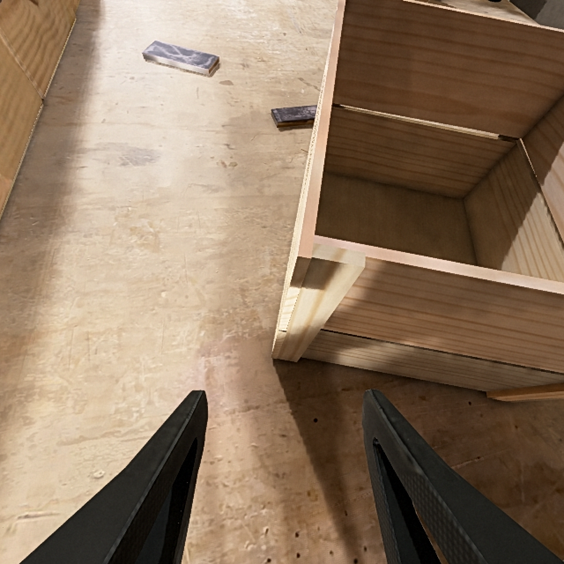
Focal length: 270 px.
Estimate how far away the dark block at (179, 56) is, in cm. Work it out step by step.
Real size ≈ 16.0 cm
Opposite edges: (146, 48), (216, 66)
Size in the image = √((216 - 146)² + (66 - 48)²) = 72 px
Distance from the camera = focal length × real size / size in the image = 270 × 16.0 / 72 = 60.0 cm
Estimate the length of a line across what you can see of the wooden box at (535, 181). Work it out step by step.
Real size ≈ 40.9 cm
Opposite edges: (497, 400), (563, 30)
Size in the image = √((563 - 497)² + (400 - 30)²) = 376 px
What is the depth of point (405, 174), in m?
0.452
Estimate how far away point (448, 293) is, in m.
0.139
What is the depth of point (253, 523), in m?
0.251
